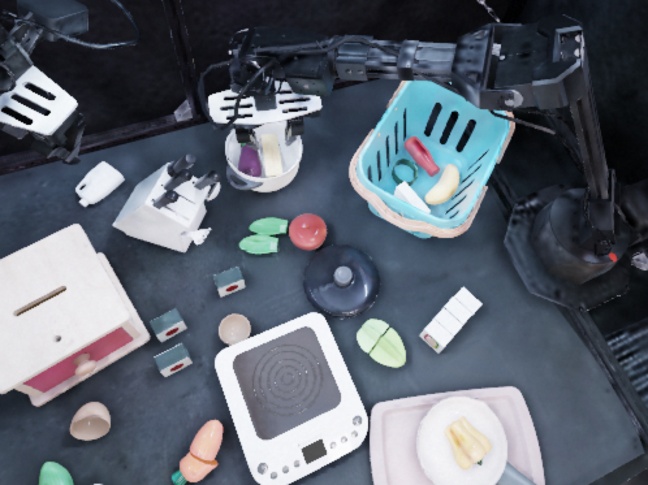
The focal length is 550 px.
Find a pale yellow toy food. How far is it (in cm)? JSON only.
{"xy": [272, 169], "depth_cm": 86.0}
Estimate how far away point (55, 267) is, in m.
0.667
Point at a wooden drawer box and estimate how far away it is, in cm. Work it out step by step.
Position in the image: (44, 310)
Endpoints: (16, 252), (80, 380)
Size in pixels = sqrt((80 - 16)**2 + (380 - 252)**2) = 143 px
Physical size ~ 18.0 cm
Depth = focal length * physical size / size in pixels = 550 * 18.0 / 143 = 69.2 cm
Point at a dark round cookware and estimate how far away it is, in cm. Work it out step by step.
Position in the image: (337, 289)
Endpoints: (303, 281), (379, 281)
Size in pixels = 379 - 303 = 76 px
Physical size ~ 11.3 cm
Depth = focal length * physical size / size in pixels = 550 * 11.3 / 76 = 81.8 cm
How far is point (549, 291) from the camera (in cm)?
83.9
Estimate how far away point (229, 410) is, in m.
0.719
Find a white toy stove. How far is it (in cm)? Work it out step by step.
Position in the image: (284, 438)
Endpoints: (262, 333), (319, 467)
Size in pixels = sqrt((319 - 262)**2 + (467 - 333)**2) = 146 px
Physical size ~ 18.1 cm
Depth = focal length * physical size / size in pixels = 550 * 18.1 / 146 = 68.2 cm
